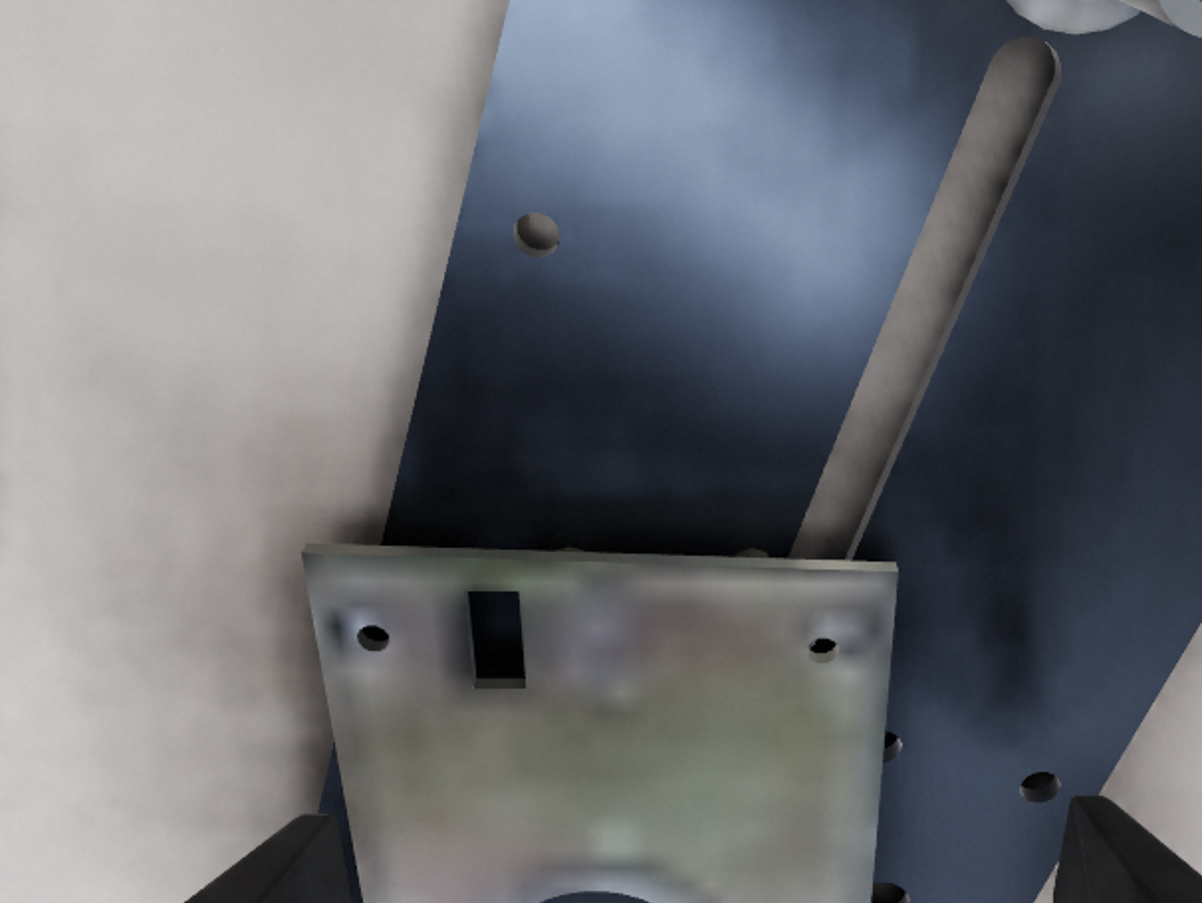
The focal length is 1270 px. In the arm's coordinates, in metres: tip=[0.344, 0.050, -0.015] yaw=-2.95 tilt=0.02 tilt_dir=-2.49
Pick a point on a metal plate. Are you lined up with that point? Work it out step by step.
Metal plate: pixel (703, 715)
Going straight down, the gripper lands at: (703, 808)
Gap right in the picture ≈ 0.000 m
Gap up in the picture ≈ 0.011 m
Picture right, in the arm's axes = (cos(yaw), sin(yaw)) = (cos(-2.95), sin(-2.95)) = (-0.982, -0.190)
Picture up, in the arm's axes = (-sin(yaw), cos(yaw)) = (0.190, -0.982)
Move = gap right · picture right + gap up · picture up = 0.000 · (-0.982, -0.190) + 0.011 · (0.190, -0.982) = (0.002, -0.011) m
Target = tip + move = (0.344, 0.050) + (0.002, -0.011) = (0.346, 0.039) m
Distance to move = √(0.002² + (-0.011)²) = 0.011 m
Lined up (within 0.02 m)? 0.011 < 0.02, so yes
